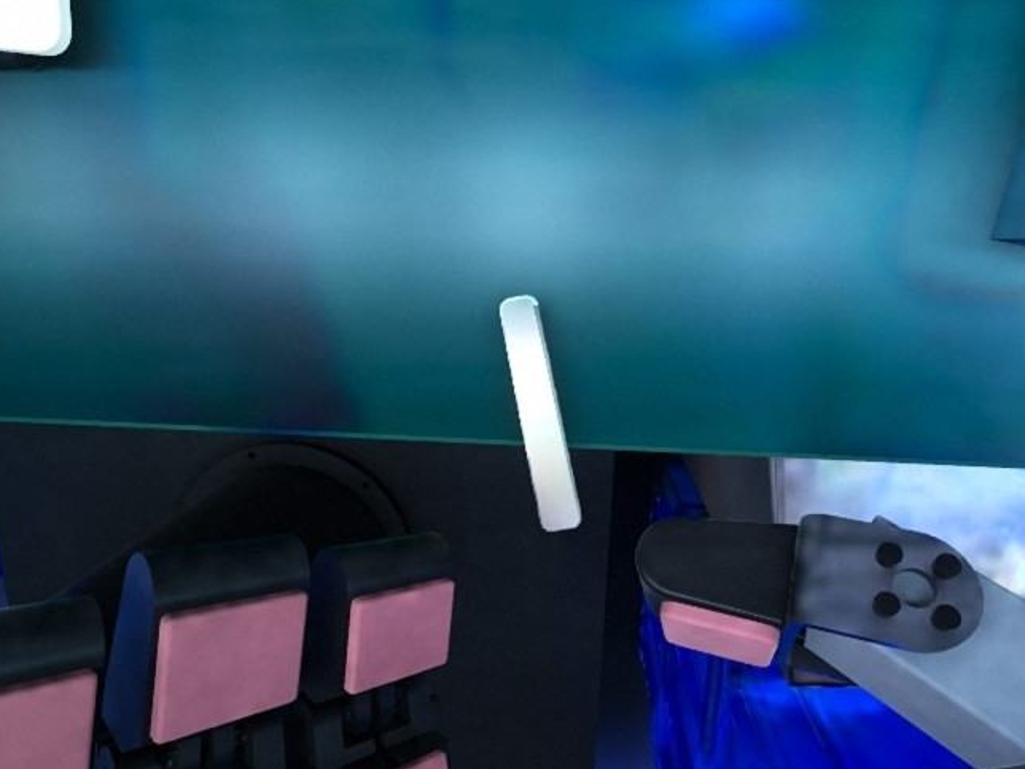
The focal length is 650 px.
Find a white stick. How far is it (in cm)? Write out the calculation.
Location: (532, 378)
Edge pixels: (516, 296), (562, 530)
Size in pixels = sqrt((562 - 516)^2 + (530 - 296)^2) = 238 px
Physical size ≈ 6.7 cm
Distance from the camera = focal length * physical size / size in pixels = 650 * 6.7 / 238 = 18.3 cm
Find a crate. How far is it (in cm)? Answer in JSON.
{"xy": [701, 720], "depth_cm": 58.2}
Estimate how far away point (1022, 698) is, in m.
0.096
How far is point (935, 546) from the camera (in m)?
0.105
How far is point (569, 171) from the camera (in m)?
0.167
